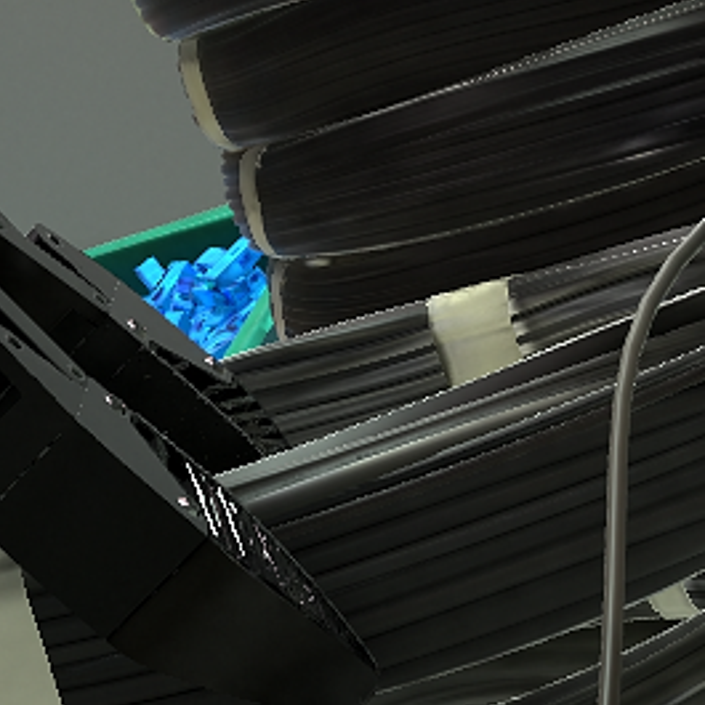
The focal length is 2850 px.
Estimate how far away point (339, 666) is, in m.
0.51
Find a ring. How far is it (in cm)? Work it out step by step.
Position in the image: (448, 150)
Edges: (459, 82), (505, 221)
Span in pixels = sqrt((505 - 459)^2 + (221 - 82)^2) = 146 px
True span ≈ 3.8 cm
Depth = focal length * true span / span in pixels = 2850 * 3.8 / 146 = 74.2 cm
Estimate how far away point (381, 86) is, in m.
0.76
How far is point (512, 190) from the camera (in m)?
0.73
